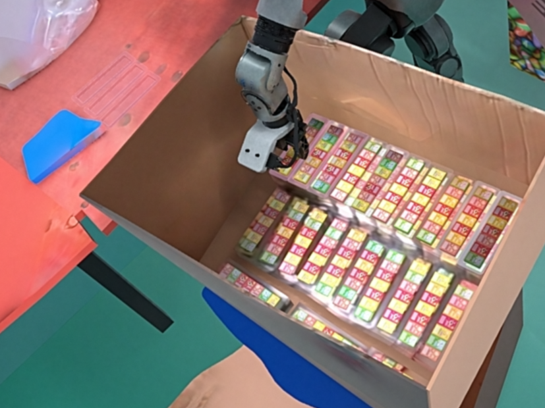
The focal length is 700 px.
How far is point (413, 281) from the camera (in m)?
1.057
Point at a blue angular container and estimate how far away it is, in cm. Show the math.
Location: (40, 163)
Edges: (25, 165), (85, 119)
Apparent size = sqrt((85 - 25)**2 + (165 - 119)**2) = 76 px
Real size ~ 13.3 cm
Distance = focal length * real size / apparent size = 700 * 13.3 / 76 = 122.5 cm
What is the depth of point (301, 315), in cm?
107.8
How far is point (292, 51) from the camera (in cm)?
109.7
